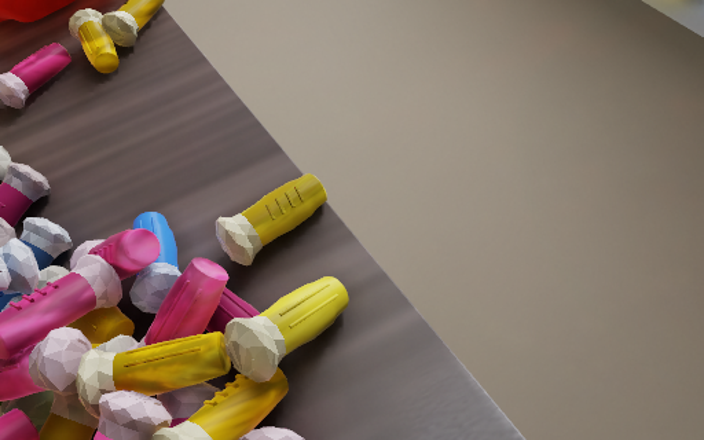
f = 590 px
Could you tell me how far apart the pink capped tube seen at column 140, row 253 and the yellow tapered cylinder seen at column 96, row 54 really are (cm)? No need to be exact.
21

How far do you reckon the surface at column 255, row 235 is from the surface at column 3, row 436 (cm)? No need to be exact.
12

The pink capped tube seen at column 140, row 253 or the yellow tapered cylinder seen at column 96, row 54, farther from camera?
yellow tapered cylinder

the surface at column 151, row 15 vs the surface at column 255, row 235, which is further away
surface at column 151, row 15

